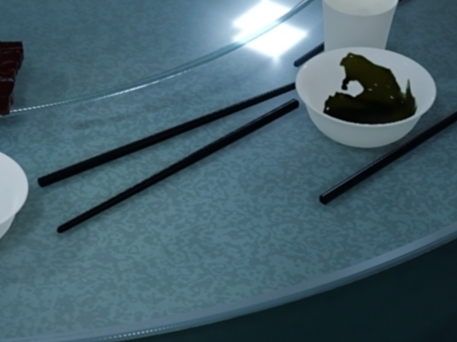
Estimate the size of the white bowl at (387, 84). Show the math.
Actual size ~ 11.2 cm
Opposite edges: (300, 97), (435, 97)
Size in pixels = 435 - 300 = 135 px
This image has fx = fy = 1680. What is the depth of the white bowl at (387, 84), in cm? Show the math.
Distance = focal length * actual size / size in pixels = 1680 * 11.2 / 135 = 139.4 cm
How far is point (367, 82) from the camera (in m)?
1.459
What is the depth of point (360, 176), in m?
1.375
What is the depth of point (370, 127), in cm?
136.5
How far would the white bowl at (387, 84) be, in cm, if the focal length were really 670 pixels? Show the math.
Distance = focal length * actual size / size in pixels = 670 * 11.2 / 135 = 55.6 cm
